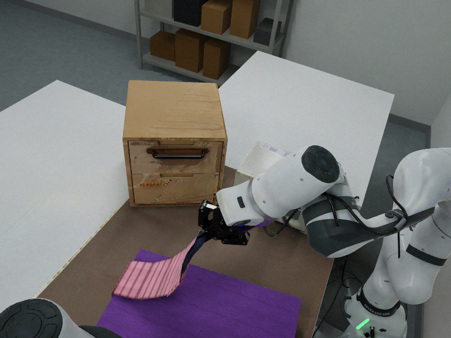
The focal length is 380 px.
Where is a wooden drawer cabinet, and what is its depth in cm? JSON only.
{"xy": [176, 161], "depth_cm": 128.9}
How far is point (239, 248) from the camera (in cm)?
134.8
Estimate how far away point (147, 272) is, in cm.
109.4
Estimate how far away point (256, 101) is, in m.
2.043
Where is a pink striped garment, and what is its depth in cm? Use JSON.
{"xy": [153, 279], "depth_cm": 104.6}
